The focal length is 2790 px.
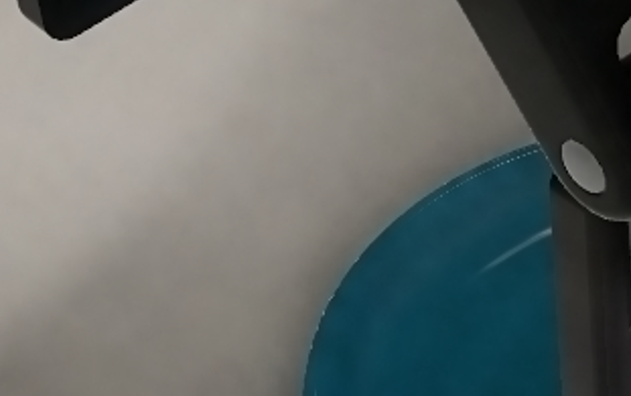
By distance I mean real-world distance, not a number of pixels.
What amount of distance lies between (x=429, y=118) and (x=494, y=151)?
1.2 centimetres

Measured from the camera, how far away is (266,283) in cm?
39.7

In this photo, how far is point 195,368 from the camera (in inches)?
15.23

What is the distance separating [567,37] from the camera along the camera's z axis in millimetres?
225

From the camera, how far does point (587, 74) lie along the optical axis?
22.5 cm

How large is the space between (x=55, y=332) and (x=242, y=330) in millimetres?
27

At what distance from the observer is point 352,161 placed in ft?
1.356

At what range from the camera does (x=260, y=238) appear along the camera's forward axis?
0.404m

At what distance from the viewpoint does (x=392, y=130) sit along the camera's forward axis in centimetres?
41.7

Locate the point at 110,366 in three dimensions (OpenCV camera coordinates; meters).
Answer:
(-0.029, 0.024, 0.389)

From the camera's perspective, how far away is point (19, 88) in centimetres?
43.3

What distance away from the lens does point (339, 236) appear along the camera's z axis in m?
0.402

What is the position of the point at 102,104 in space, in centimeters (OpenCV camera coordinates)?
(-3.3, -1.4, 42.8)

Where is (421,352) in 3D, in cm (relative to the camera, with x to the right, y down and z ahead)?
(1.4, 2.1, 37.9)
